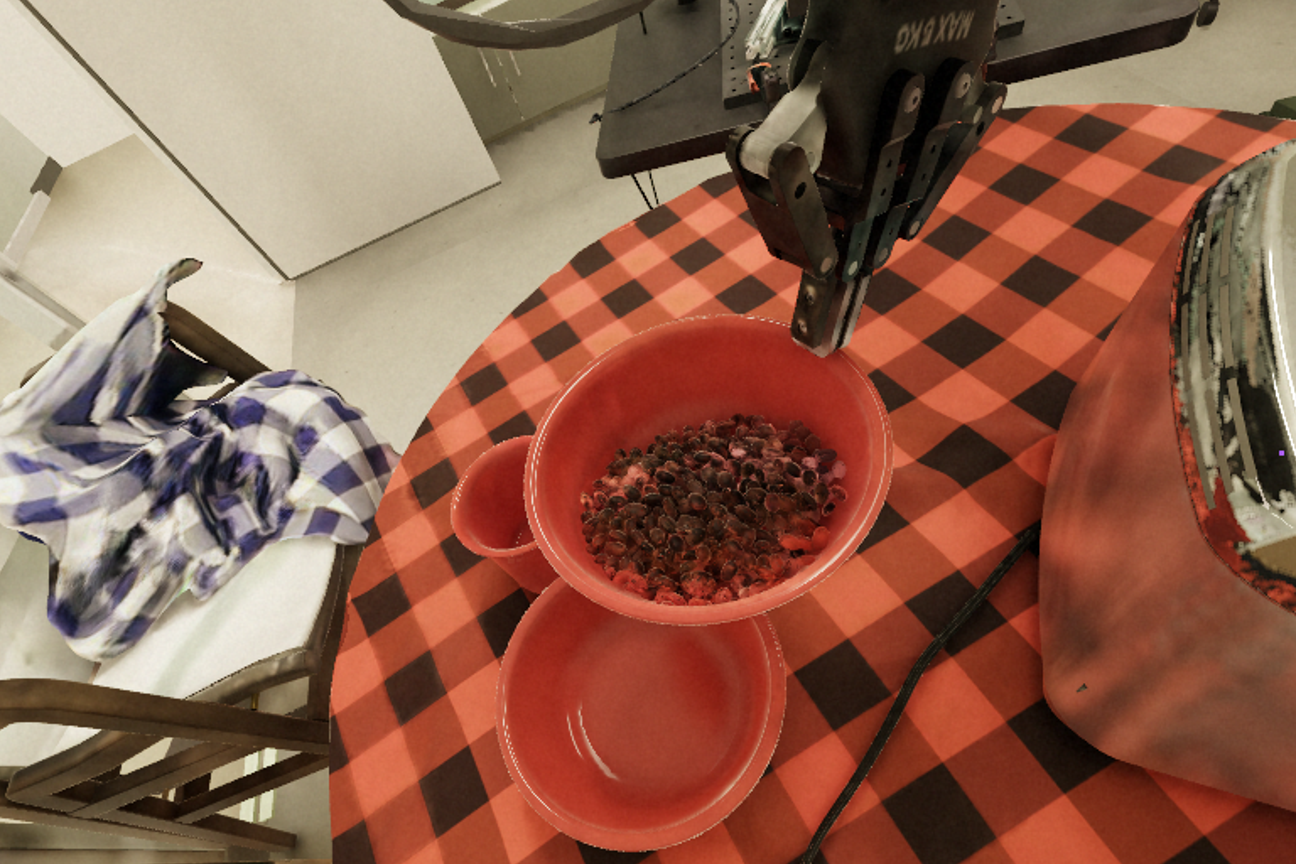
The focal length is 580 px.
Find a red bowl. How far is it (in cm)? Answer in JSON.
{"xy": [711, 363], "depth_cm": 30.9}
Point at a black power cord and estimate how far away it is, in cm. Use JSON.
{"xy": [1026, 539], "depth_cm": 35.5}
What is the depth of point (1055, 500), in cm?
32.0
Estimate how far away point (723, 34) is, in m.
0.737
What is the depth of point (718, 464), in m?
0.287
